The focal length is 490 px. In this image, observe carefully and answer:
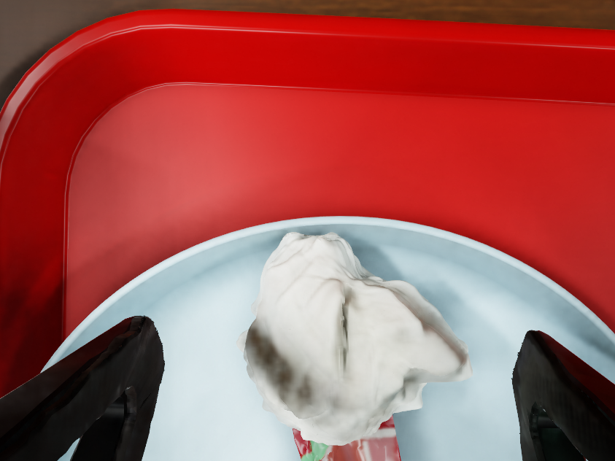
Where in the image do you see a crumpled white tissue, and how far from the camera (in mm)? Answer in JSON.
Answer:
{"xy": [347, 366], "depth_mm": 107}

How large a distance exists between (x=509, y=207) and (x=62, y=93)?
12.8 centimetres

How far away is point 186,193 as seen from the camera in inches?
5.71

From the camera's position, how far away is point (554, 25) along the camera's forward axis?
0.14 meters

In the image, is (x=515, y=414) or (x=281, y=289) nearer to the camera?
(x=281, y=289)

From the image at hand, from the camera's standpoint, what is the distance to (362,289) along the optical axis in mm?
113

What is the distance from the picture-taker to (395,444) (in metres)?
0.13

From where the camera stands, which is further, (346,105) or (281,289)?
(346,105)

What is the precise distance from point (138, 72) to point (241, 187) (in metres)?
0.04

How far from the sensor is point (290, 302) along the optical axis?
0.11m

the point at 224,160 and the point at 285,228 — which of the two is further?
the point at 224,160

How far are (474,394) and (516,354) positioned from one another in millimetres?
17

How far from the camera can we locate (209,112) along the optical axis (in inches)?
5.63

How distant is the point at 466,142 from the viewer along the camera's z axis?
13.9cm

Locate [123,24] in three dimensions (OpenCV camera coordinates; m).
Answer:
(-0.047, -0.053, 0.128)

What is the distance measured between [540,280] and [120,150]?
4.71 inches

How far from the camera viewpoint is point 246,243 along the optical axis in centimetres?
12.7

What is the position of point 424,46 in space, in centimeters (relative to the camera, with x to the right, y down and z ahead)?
(3.0, -4.7, 12.6)
